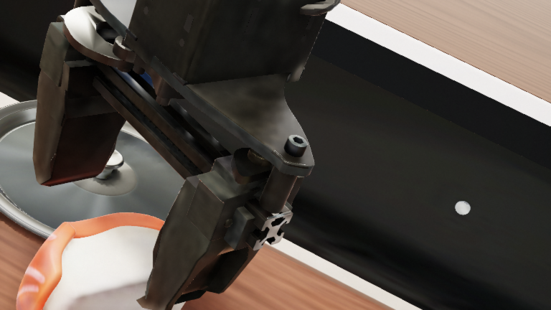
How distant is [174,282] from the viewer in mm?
241

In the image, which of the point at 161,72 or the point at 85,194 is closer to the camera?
the point at 161,72

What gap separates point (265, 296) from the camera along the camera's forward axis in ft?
1.059

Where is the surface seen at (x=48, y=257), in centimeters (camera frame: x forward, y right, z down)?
(25.5, -6.4, 2.9)

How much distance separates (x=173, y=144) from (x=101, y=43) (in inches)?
1.36

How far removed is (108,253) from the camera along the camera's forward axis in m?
0.268

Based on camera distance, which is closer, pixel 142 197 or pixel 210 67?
pixel 210 67

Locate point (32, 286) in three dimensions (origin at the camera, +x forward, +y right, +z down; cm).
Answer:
(25.7, -6.9, 3.8)

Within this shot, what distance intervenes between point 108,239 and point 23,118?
0.349ft

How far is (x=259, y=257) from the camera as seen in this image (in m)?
0.341

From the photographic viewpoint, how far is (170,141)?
0.250 metres

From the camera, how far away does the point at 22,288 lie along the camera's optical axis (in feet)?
0.861

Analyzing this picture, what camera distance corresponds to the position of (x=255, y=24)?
0.764ft

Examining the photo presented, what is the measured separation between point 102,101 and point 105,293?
0.058 meters

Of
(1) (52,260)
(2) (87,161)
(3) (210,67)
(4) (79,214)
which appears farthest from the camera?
(4) (79,214)

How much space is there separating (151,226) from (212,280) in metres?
0.035

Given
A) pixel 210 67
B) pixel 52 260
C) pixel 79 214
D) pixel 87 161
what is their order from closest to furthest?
pixel 210 67
pixel 52 260
pixel 87 161
pixel 79 214

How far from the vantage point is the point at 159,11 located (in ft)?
0.761

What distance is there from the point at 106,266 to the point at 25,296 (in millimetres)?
24

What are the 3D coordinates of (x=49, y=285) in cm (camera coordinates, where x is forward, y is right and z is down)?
(25.3, -6.3, 3.7)

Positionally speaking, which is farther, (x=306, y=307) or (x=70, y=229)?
(x=306, y=307)

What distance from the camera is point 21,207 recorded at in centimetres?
31.4

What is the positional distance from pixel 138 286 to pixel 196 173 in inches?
1.87
